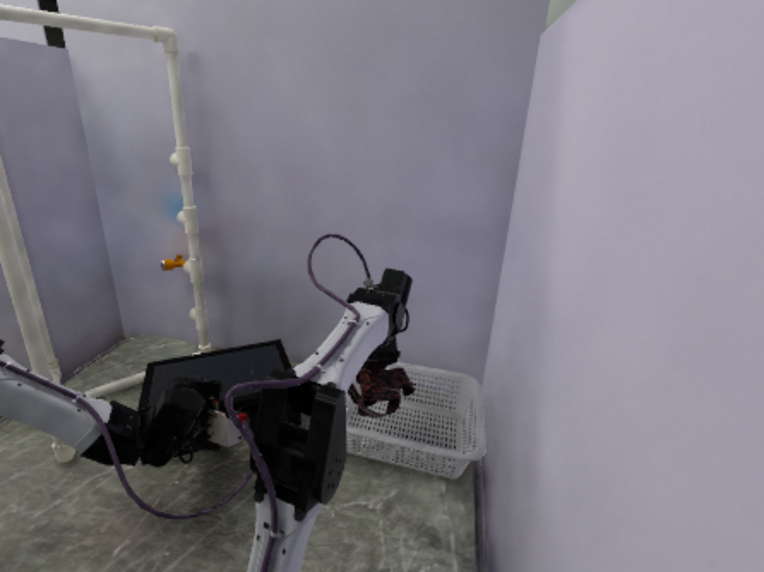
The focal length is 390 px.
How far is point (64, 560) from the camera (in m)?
0.654
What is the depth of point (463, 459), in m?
0.740
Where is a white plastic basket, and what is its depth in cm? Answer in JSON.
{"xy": [466, 396], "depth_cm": 96.5}
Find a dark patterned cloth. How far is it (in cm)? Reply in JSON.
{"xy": [384, 387], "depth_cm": 78.6}
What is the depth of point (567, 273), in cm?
46.3
